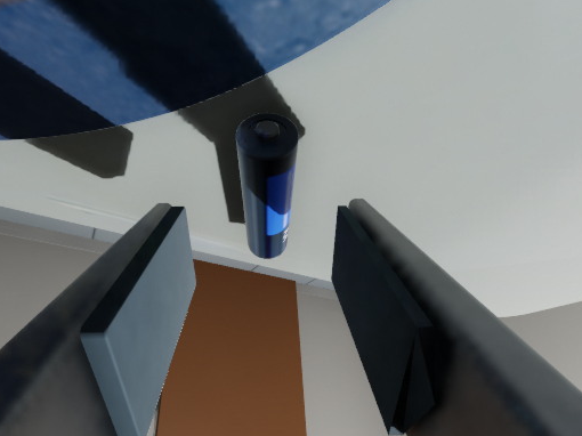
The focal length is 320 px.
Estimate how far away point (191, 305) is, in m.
1.72
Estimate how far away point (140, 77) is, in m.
0.06
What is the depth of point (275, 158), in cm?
6.8
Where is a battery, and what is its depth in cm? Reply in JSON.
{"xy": [265, 214], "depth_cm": 8.6}
